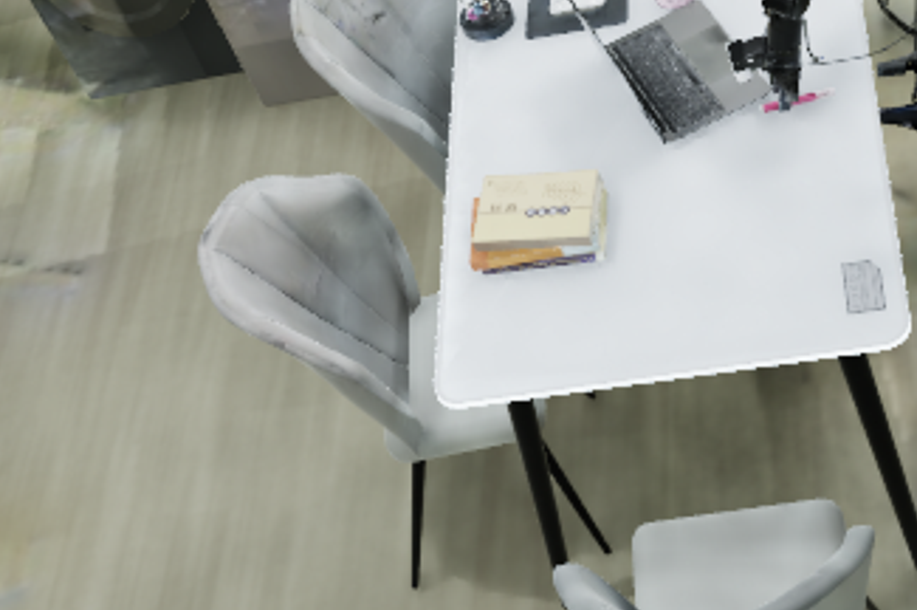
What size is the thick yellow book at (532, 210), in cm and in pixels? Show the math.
Actual span ≈ 21.0 cm
Edges: (477, 213), (597, 207)
Span in the image = √((597 − 477)² + (213 − 207)²) = 120 px
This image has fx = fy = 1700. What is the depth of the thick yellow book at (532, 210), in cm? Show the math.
Distance from the camera = focal length × actual span ÷ span in the image = 1700 × 21.0 ÷ 120 = 297.5 cm
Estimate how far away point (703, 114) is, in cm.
296.2
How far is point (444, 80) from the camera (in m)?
3.509
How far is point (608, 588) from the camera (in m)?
2.567
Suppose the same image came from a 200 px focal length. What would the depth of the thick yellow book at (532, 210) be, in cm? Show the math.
Distance from the camera = focal length × actual span ÷ span in the image = 200 × 21.0 ÷ 120 = 35.0 cm
